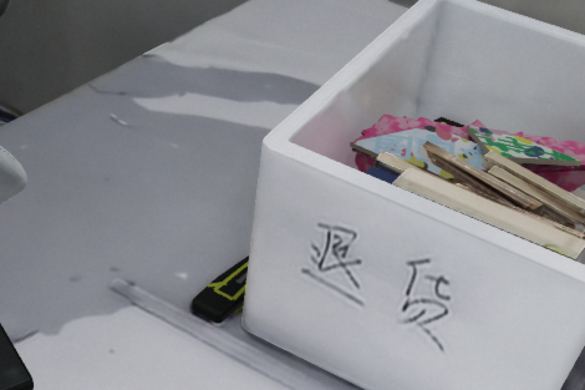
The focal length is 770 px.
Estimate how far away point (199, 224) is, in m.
0.815
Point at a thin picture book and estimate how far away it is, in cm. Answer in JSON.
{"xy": [532, 152], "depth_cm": 70.8}
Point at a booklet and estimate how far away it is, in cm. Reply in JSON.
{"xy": [556, 206], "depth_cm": 61.6}
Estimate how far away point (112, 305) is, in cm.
70.9
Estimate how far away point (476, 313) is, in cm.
56.6
